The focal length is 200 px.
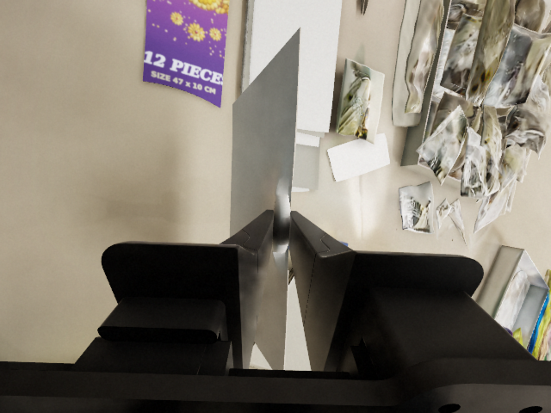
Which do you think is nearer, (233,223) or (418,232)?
(233,223)

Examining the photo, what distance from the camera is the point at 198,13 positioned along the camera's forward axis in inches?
9.59

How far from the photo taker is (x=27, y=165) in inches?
7.95

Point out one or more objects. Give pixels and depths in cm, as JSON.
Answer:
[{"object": "white card", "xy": [356, 152], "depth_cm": 35.3}, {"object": "grey box", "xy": [495, 287], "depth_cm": 54.6}, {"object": "purple orange printed card", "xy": [176, 59], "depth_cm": 23.9}, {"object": "clear packet", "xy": [422, 67], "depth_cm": 35.1}, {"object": "green white packet", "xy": [360, 85], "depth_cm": 31.5}]

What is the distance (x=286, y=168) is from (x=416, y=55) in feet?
1.318

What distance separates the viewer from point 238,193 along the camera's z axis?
0.214 metres

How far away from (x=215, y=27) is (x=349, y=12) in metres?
0.230

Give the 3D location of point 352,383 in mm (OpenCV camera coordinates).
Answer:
(12, 27, 30)

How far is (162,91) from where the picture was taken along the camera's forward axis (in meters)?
0.239

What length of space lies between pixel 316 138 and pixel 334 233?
166 mm

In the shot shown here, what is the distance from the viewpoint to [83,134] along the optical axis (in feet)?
0.709

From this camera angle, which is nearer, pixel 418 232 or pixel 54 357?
pixel 54 357

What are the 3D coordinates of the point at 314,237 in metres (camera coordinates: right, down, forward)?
(0.015, 0.012, 0.076)

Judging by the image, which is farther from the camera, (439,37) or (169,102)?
(439,37)

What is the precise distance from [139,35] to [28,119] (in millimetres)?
145

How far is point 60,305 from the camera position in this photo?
222 mm

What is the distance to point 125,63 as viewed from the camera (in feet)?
0.733

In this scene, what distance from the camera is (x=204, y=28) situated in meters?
0.247
